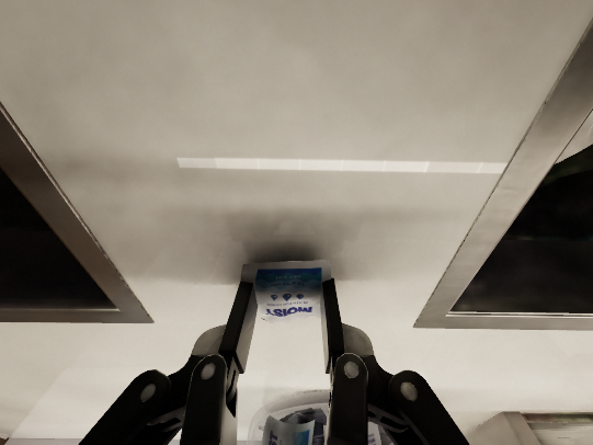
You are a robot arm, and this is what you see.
Q: The surface at x=292, y=293 is it farther from camera than the surface at x=220, y=181?
A: Yes.
Q: Which is closer to the camera if you compare the surface at x=434, y=63 and the white sachet seen at x=300, y=289?
A: surface at x=434, y=63
Q: what's the real distance the white sachet seen at x=300, y=289 to the surface at x=500, y=374
Measure in mm.
A: 228
